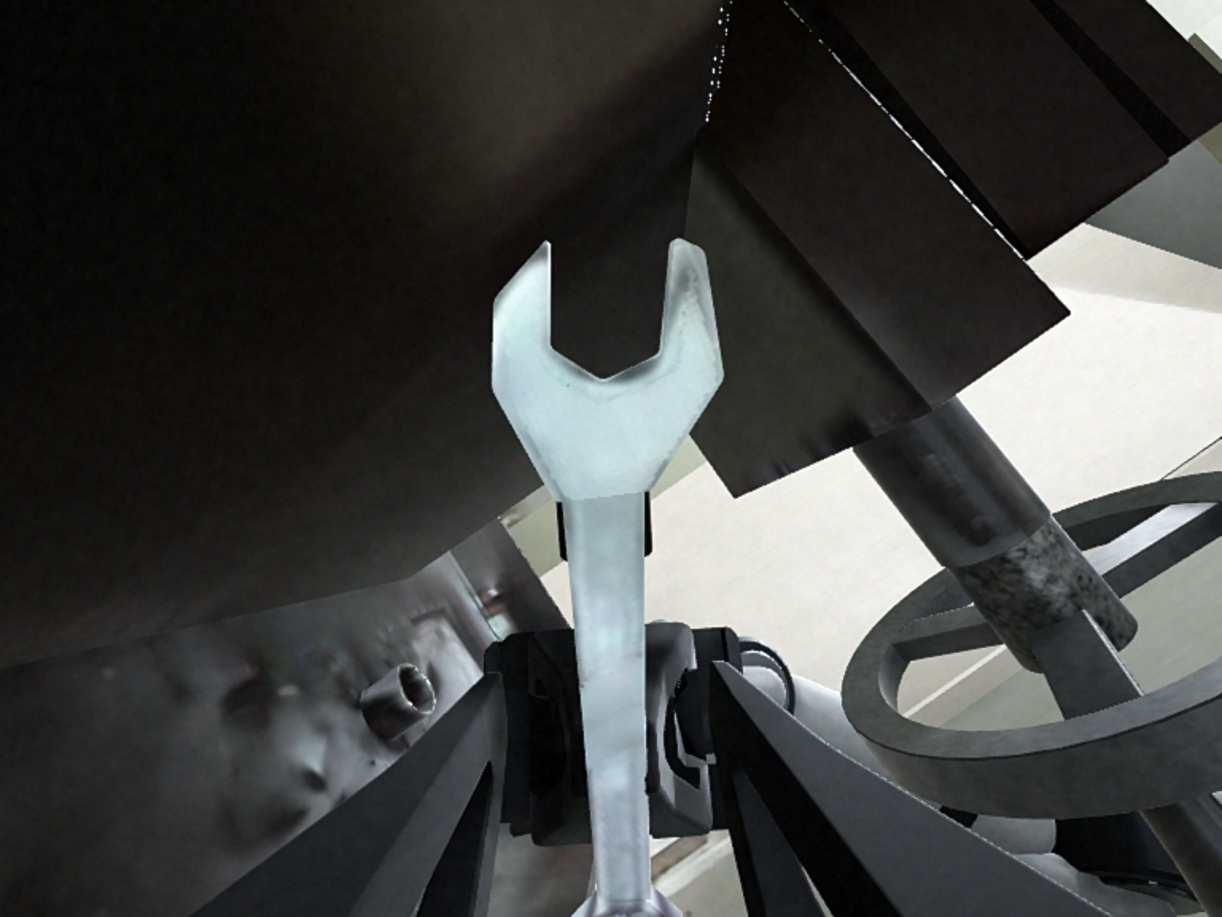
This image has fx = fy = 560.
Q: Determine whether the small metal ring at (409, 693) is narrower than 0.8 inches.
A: nope
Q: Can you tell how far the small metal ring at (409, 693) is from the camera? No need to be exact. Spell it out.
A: ten inches
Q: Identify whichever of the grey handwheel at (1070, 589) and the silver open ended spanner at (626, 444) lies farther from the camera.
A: the grey handwheel
